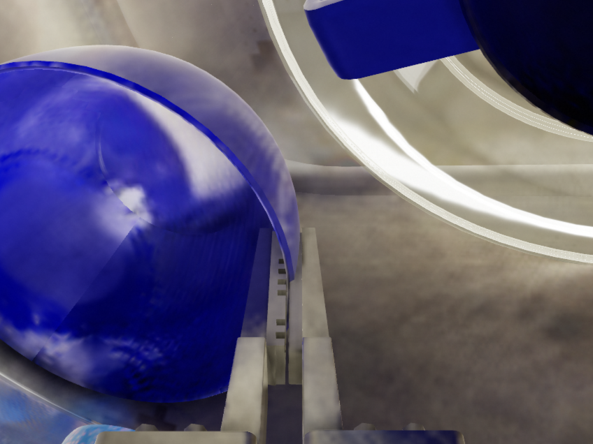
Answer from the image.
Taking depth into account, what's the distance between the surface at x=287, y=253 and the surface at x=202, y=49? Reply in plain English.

The straight-line distance between the surface at x=287, y=253 and the surface at x=202, y=49 is 11.0 cm.

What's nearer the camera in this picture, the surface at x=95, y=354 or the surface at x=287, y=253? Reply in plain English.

In the comparison between the surface at x=95, y=354 and the surface at x=287, y=253, the closer to the camera is the surface at x=287, y=253.

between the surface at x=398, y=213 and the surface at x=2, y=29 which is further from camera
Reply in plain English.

Comparing how far the surface at x=398, y=213 and the surface at x=2, y=29 are from the camera, the farther is the surface at x=398, y=213.

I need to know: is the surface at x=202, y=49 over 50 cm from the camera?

no

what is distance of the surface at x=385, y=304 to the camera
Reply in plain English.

Seen from the camera, the surface at x=385, y=304 lies at a depth of 22.7 cm.

